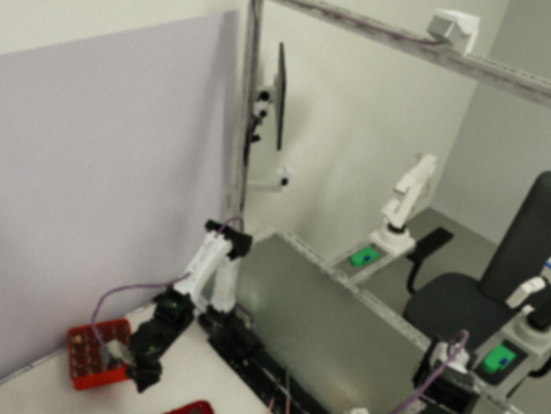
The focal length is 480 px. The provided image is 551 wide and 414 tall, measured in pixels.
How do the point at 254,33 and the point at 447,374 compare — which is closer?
the point at 447,374

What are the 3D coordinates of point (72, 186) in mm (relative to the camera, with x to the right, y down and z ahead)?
(-517, -52, 1192)

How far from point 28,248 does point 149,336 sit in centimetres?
43.0

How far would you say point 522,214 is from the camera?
1904 millimetres

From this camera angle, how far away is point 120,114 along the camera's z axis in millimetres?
1199

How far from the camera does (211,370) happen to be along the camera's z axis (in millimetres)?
1373

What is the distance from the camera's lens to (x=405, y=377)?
4.734ft

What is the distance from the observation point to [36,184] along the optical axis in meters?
1.12

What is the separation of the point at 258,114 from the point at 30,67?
61.5cm

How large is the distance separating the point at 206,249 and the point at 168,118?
0.40 meters

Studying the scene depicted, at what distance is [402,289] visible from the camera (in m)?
2.81

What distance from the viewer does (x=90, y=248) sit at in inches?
51.98

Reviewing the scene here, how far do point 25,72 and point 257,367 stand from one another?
979 mm

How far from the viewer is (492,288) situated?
6.886 feet

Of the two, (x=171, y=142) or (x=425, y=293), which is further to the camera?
(x=425, y=293)

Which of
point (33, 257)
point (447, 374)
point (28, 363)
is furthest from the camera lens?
point (28, 363)

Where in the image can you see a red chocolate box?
[78,382]

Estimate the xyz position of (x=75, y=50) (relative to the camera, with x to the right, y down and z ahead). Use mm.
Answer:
(-437, -339, 1049)
